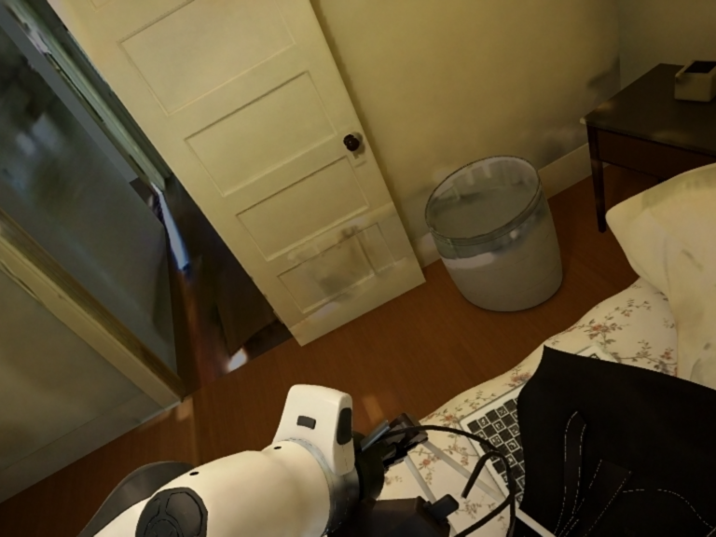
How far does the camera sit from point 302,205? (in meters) 1.96m
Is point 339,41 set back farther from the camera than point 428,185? no
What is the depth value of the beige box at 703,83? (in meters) 1.64m
